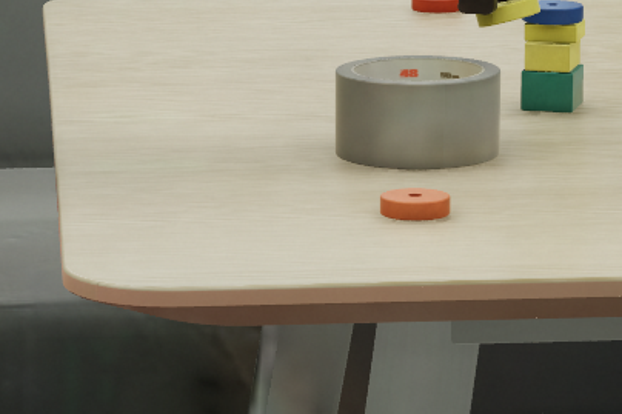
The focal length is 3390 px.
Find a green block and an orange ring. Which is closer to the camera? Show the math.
Green block: at (533, 93), depth ≈ 203.6 cm
Orange ring: at (421, 202), depth ≈ 173.7 cm
Comparison: 173.7 < 203.6
Closer: orange ring
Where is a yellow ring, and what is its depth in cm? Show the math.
Pixel: (530, 8)
Edge pixels: (477, 18), (538, 3)
Span in the image = √((538 - 477)² + (18 - 3)²) = 63 px
Physical span ≈ 3.6 cm
Depth = focal length × physical span / span in the image = 3390 × 3.6 / 63 = 193.7 cm
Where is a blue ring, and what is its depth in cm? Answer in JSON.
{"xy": [570, 14], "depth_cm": 202.8}
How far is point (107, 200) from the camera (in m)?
1.78
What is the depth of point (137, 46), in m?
2.26
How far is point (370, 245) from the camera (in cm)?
168.5
